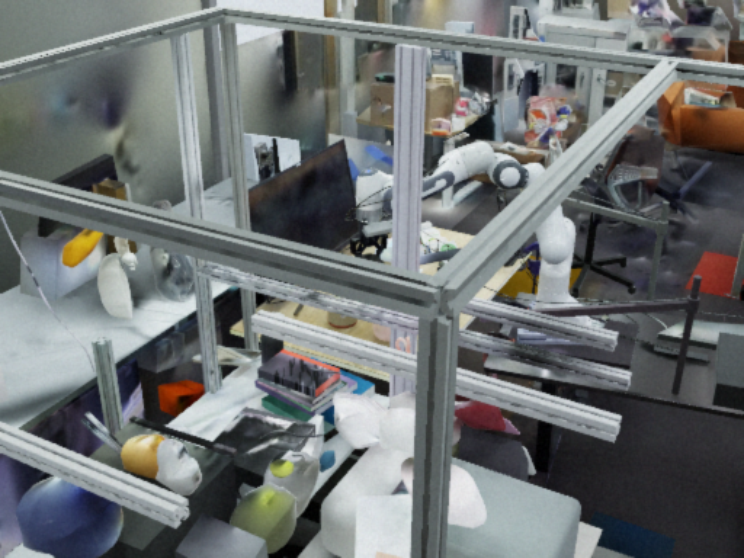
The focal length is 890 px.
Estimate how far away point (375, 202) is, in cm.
299.8
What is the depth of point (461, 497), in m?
2.200
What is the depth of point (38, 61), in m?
2.065
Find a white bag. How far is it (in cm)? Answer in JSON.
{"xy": [121, 300], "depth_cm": 317.1}
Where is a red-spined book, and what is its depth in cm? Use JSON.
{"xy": [295, 379], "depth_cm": 279.4}
